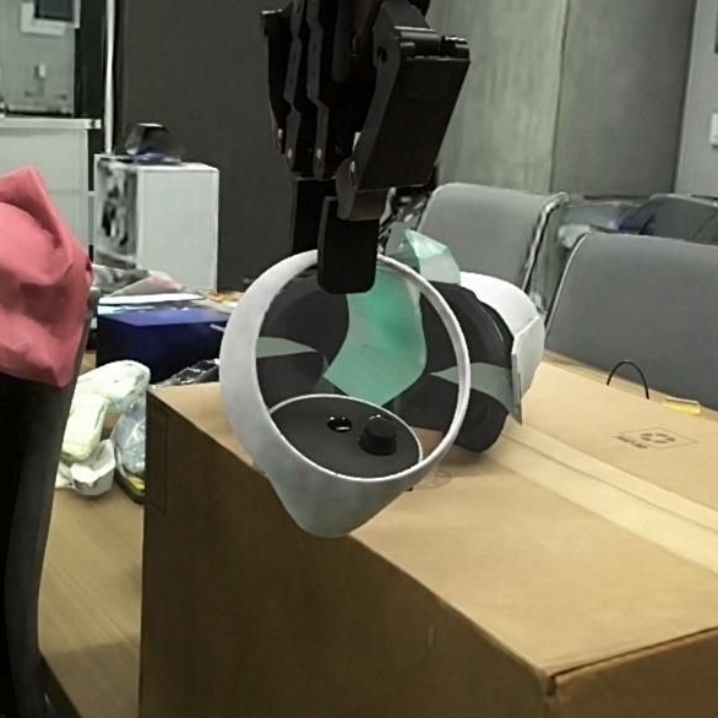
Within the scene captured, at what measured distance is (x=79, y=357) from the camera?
2.670 ft

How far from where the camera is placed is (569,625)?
0.475 metres

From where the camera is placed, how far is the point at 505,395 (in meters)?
0.649

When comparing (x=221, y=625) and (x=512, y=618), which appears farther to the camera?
(x=221, y=625)

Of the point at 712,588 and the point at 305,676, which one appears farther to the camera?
the point at 305,676

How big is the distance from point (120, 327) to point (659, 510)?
1354 mm

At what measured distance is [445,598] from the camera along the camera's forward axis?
0.495m

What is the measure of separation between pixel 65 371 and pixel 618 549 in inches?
14.23

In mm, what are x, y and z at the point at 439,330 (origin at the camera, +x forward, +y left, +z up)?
(768, -55, 20)

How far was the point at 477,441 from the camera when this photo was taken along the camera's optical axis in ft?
2.299

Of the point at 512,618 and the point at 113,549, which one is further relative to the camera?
the point at 113,549

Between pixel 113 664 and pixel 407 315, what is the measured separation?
1.642ft

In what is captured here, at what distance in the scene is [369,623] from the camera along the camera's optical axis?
0.553 meters

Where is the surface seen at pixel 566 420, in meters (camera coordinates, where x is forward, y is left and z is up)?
(0.796, -0.147, -0.044)

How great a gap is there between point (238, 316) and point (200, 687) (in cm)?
41.3

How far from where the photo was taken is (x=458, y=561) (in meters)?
0.535

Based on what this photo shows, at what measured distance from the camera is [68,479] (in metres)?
1.368
